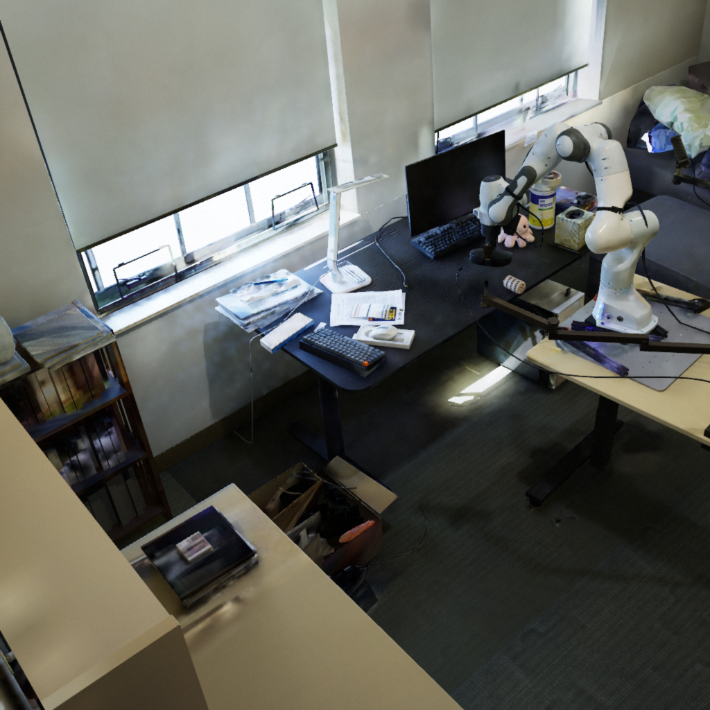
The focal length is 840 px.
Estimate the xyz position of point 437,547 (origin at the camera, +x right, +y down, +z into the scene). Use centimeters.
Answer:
(31.8, 73.9, 321.5)

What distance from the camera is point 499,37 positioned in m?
3.984

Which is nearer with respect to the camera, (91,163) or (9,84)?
(9,84)

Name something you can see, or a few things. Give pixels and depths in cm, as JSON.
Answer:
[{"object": "dark keyboard", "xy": [349, 355], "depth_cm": 294.3}, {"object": "desk lamp", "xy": [331, 280], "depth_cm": 342.6}, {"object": "dark rectangular slab", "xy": [182, 578], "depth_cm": 217.5}, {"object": "white papers", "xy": [342, 304], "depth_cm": 329.2}]

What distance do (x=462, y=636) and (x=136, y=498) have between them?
1.364 m

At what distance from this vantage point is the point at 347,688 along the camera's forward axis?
1.964 meters

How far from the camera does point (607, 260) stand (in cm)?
283.2

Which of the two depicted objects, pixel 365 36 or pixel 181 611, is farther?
pixel 365 36

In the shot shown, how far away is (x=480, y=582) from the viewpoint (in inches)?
120.81

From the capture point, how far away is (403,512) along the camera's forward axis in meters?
3.372

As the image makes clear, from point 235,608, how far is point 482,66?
288.6cm

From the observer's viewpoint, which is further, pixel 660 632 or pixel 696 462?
pixel 696 462

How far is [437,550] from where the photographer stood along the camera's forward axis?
3.204m

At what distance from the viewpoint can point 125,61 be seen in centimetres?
285.9

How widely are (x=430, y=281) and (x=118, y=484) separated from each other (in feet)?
4.795

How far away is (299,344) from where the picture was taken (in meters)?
3.073

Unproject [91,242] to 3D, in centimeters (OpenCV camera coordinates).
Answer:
(-96.7, -41.3, 306.5)

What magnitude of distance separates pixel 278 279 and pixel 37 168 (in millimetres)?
1003
